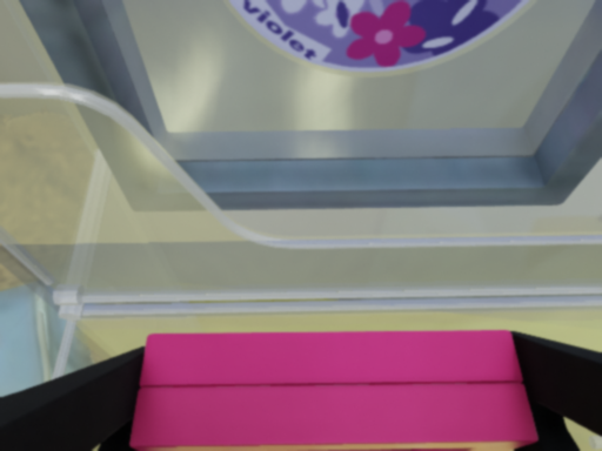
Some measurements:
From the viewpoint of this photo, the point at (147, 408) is 3 inches away.
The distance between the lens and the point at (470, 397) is 3 inches.
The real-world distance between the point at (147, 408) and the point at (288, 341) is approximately 1 inch.
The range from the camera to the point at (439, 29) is 3 inches.
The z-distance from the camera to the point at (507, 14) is 3 inches.
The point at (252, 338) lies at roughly 3 inches from the camera.
